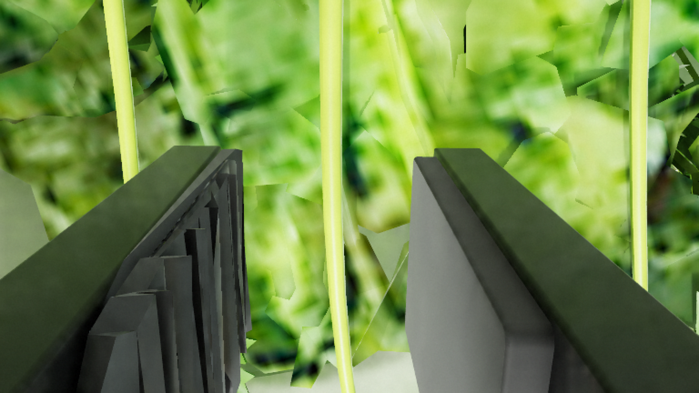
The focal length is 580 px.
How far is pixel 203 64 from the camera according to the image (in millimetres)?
102

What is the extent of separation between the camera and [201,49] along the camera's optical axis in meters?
0.102

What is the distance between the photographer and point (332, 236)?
0.101m

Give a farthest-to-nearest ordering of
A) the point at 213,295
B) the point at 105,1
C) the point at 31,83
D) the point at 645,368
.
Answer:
1. the point at 31,83
2. the point at 105,1
3. the point at 213,295
4. the point at 645,368

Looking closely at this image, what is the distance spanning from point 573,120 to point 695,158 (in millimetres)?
26

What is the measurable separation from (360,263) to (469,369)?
0.231 feet

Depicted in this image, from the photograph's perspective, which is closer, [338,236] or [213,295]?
[213,295]

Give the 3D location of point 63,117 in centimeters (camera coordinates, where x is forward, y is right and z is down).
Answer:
(12.0, -5.9, -1.6)

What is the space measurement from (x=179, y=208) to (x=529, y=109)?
70mm

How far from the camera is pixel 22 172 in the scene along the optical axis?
11.8 cm

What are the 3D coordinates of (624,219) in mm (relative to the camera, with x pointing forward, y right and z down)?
(105, 50, 4)

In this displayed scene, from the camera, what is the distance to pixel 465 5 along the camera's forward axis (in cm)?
10.7

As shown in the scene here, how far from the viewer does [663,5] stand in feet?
0.316

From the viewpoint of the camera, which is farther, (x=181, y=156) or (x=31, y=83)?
(x=31, y=83)

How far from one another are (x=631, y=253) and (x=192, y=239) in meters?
0.085

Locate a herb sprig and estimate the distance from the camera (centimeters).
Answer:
(637,33), 9.3 centimeters

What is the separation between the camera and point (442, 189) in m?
0.064

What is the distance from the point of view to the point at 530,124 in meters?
0.103

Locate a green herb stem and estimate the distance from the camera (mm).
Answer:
(123, 120), 96 mm
